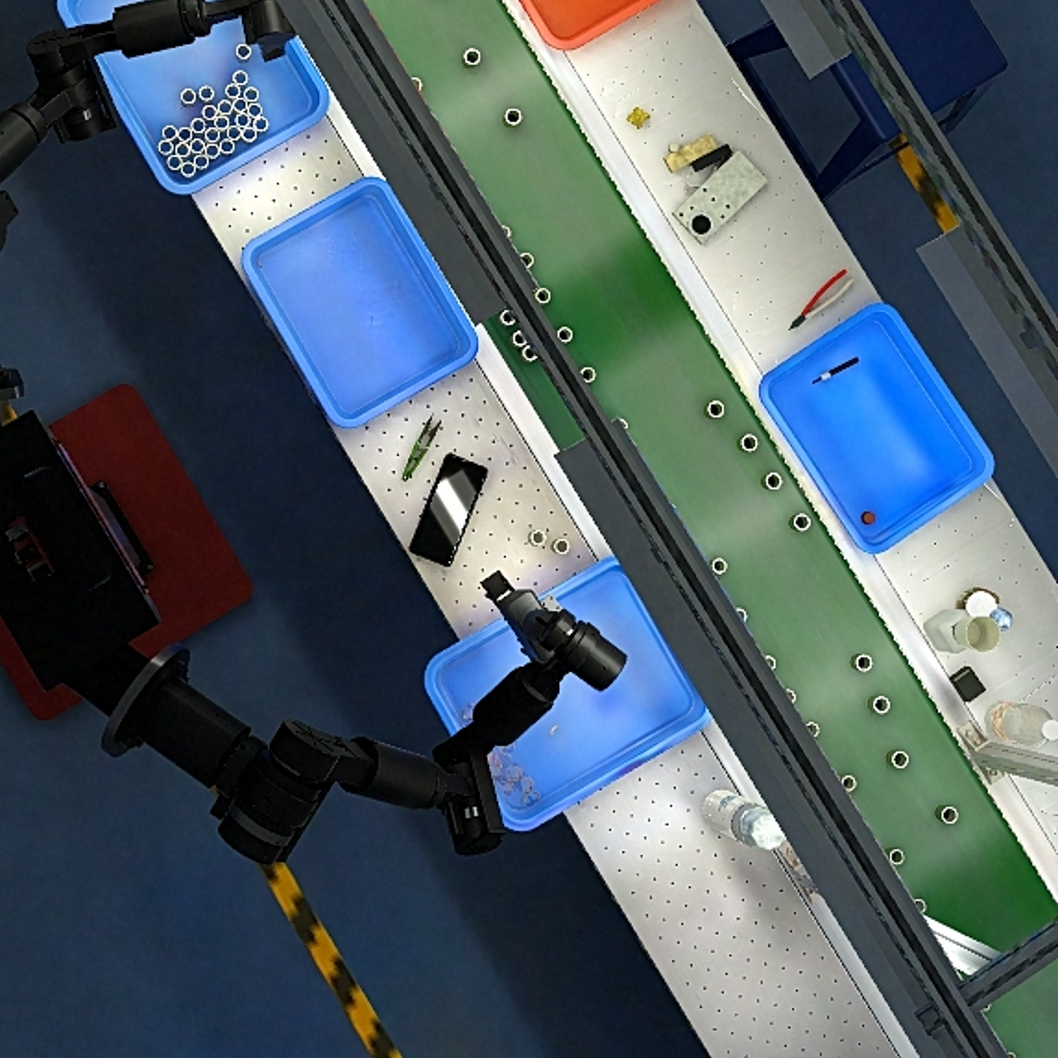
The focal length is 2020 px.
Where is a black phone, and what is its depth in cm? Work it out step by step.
Position in the image: (460, 477)
Edge pixels: (428, 559), (468, 459)
Apparent span = √((468 − 428)² + (559 − 459)²) = 108 px
True span ≈ 16.5 cm
Distance from the camera = focal length × true span / apparent span = 2020 × 16.5 / 108 = 308.6 cm
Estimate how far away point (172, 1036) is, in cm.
371.0
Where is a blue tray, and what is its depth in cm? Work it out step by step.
Position in the image: (922, 455)
Edge pixels: (817, 339), (935, 516)
Apparent span = √((935 − 817)² + (516 − 339)²) = 213 px
True span ≈ 33.1 cm
Distance from the camera = focal length × true span / apparent span = 2020 × 33.1 / 213 = 313.9 cm
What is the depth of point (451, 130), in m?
3.197
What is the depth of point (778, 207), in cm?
322.0
